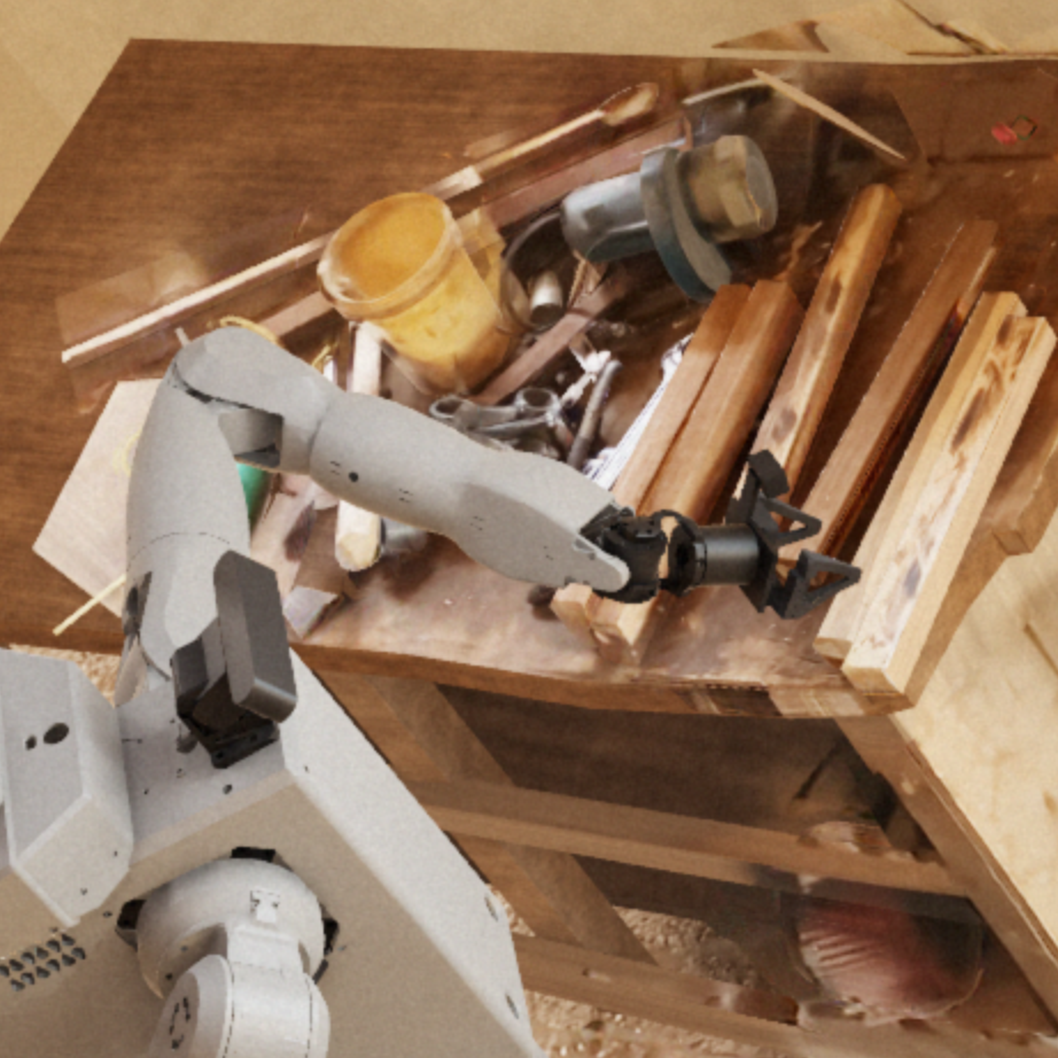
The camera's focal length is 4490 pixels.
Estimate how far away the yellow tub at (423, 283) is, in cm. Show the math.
Real size ≈ 23.1 cm
Opposite edges: (351, 217), (497, 363)
Size in pixels = √((497 - 351)² + (363 - 217)²) = 206 px
Depth = focal length · real size / size in pixels = 4490 · 23.1 / 206 = 503.5 cm
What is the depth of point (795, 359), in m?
4.642
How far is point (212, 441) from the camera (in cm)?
416.6
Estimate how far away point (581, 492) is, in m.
4.176
